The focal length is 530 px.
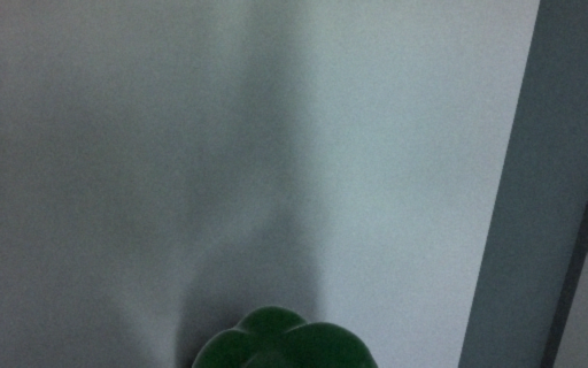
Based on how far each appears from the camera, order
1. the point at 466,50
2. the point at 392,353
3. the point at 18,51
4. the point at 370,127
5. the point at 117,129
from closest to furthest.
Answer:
1. the point at 18,51
2. the point at 117,129
3. the point at 370,127
4. the point at 466,50
5. the point at 392,353

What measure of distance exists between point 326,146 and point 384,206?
5.4cm

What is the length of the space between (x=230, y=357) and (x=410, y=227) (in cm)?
12.8

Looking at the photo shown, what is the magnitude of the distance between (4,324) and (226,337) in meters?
0.060

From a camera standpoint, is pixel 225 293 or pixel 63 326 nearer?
pixel 63 326

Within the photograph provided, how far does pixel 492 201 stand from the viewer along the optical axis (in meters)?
0.314

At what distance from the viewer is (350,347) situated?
149 millimetres

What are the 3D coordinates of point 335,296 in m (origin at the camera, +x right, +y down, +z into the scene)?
(0.018, 0.047, 0.223)

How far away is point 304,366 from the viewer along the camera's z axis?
0.144 metres

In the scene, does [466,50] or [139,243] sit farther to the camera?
[466,50]

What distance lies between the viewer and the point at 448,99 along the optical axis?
0.241m

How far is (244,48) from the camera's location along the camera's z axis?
150mm

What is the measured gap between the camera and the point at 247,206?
170mm

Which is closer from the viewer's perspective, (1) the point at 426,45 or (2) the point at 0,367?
(2) the point at 0,367

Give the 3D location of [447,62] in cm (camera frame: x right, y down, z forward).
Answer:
(6.7, -5.3, 23.1)

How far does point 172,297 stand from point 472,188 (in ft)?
0.621

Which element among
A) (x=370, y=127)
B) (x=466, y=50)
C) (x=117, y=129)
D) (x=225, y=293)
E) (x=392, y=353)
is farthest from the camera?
(x=392, y=353)

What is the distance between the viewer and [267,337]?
0.515 feet

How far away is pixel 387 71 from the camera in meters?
0.202

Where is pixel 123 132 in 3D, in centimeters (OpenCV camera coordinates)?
(-4.2, -1.3, 13.1)

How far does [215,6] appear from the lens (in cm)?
13.9

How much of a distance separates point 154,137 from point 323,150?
0.226 ft

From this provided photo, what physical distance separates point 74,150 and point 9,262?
0.029 meters
